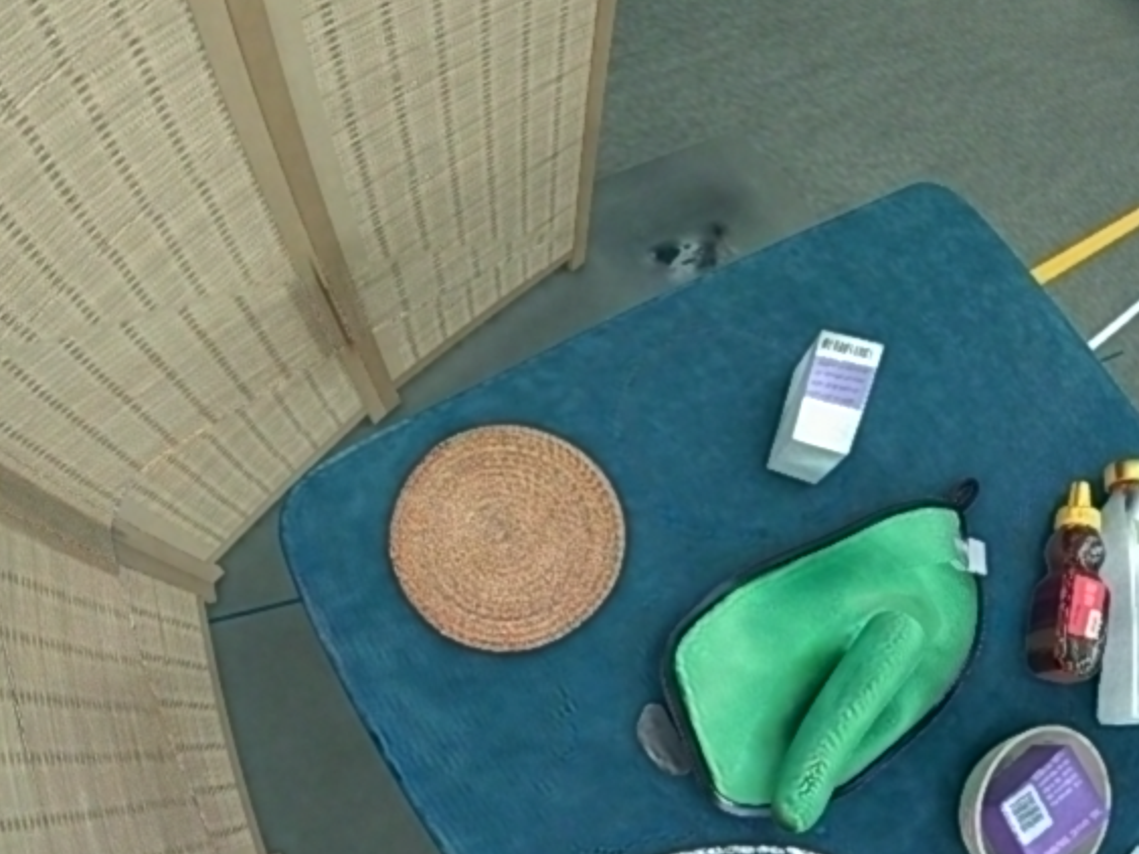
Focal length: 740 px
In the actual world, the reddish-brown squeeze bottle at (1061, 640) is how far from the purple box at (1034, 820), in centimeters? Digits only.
13.7
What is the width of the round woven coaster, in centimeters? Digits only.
15.6
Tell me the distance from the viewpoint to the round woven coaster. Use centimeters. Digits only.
47.8
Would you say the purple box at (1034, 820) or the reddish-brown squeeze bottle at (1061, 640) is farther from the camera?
reddish-brown squeeze bottle
